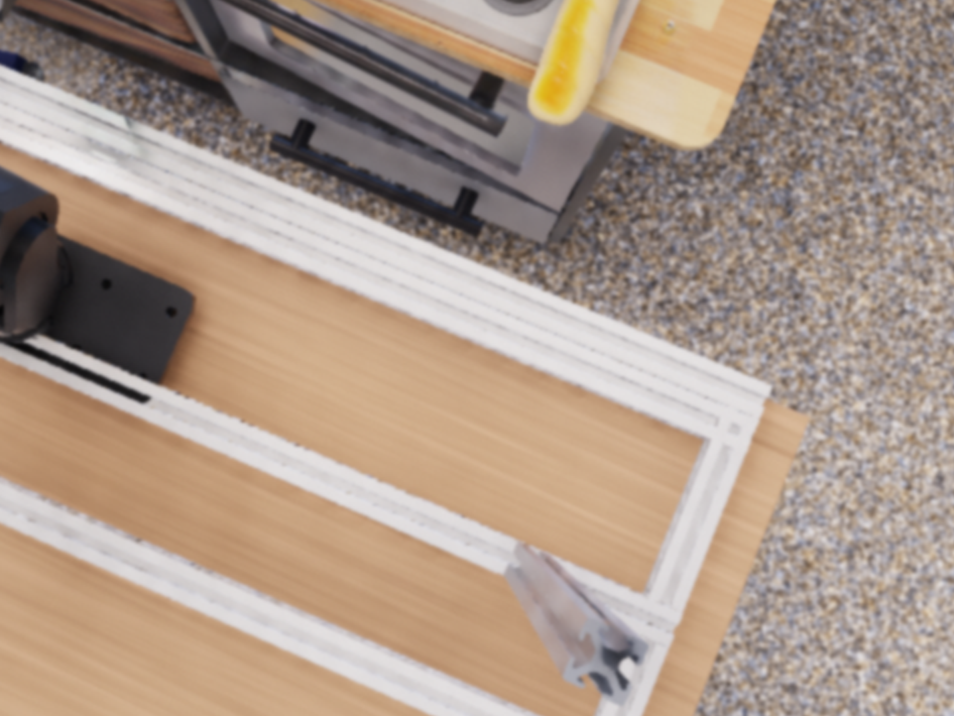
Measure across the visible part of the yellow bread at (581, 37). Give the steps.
Actual span ~ 3.1 cm
Edge pixels: (551, 27), (604, 46)
Span in the image = sqrt((604 - 551)**2 + (46 - 27)**2) = 56 px
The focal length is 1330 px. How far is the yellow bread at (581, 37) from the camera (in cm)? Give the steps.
Depth = focal length * actual span / span in the image = 1330 * 3.1 / 56 = 73.6 cm
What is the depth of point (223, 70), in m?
1.13
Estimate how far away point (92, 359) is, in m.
0.73
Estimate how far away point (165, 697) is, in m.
0.73
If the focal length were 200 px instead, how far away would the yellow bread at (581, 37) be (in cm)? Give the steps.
Depth = focal length * actual span / span in the image = 200 * 3.1 / 56 = 11.1 cm
